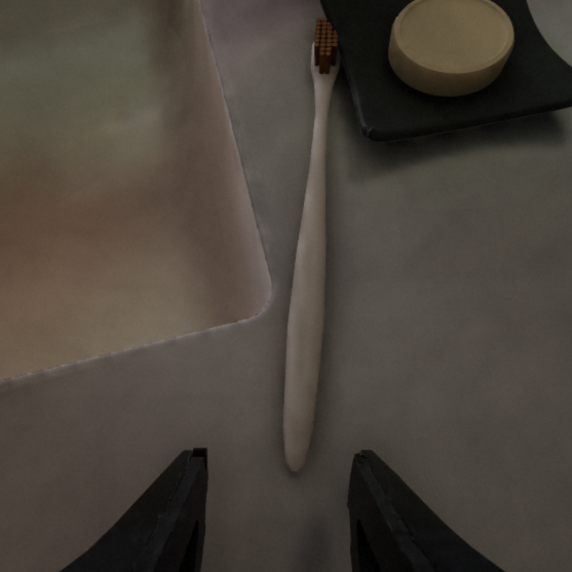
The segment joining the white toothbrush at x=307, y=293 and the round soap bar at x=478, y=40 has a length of 11.4 cm.
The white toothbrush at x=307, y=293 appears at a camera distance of 14.7 cm.
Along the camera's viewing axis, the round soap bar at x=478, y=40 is 16.7 cm out.
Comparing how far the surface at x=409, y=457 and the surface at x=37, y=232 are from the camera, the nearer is the surface at x=409, y=457.
